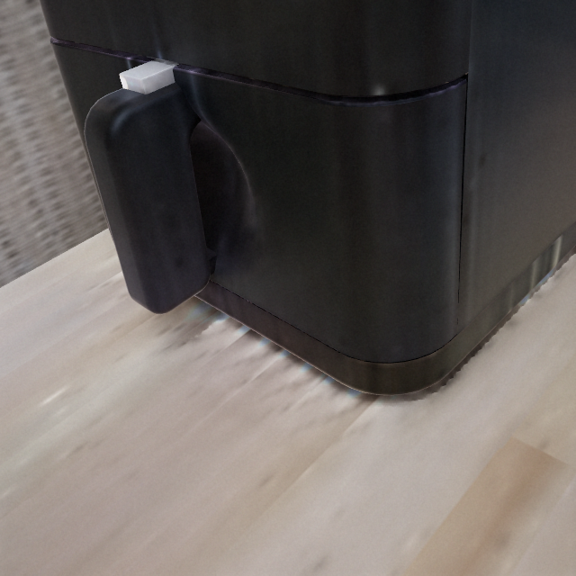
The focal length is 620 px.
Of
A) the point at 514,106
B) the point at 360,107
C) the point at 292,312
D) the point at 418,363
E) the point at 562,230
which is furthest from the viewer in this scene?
the point at 562,230

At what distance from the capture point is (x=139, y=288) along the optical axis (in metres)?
0.341

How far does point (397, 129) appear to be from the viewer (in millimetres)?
235

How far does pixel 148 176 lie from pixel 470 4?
16.6 centimetres

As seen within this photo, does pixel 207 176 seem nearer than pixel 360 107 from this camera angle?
No

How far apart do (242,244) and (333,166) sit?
4.24 inches

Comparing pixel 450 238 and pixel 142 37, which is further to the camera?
pixel 142 37

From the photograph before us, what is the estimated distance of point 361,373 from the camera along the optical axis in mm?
313

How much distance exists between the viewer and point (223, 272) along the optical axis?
0.365 m

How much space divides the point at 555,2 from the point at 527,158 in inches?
2.73

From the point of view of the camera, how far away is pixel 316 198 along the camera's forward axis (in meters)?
0.270

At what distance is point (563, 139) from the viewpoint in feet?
1.060

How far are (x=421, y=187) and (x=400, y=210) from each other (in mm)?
12

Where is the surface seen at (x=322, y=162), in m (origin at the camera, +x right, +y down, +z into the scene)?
(0.014, -0.052, 0.256)

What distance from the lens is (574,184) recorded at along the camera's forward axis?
1.170 feet

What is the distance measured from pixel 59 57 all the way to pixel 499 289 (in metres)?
0.296

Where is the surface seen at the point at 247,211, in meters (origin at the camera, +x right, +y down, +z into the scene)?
(-0.023, -0.043, 0.347)

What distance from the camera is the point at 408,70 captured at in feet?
0.733

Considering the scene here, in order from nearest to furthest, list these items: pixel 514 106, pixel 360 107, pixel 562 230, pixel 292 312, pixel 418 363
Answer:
pixel 360 107 < pixel 514 106 < pixel 418 363 < pixel 292 312 < pixel 562 230

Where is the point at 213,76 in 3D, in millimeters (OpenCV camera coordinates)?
(-34, -97, 283)

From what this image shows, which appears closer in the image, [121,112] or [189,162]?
[121,112]

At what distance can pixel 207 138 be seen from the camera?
0.354 m

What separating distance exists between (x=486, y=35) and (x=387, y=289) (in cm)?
11.0
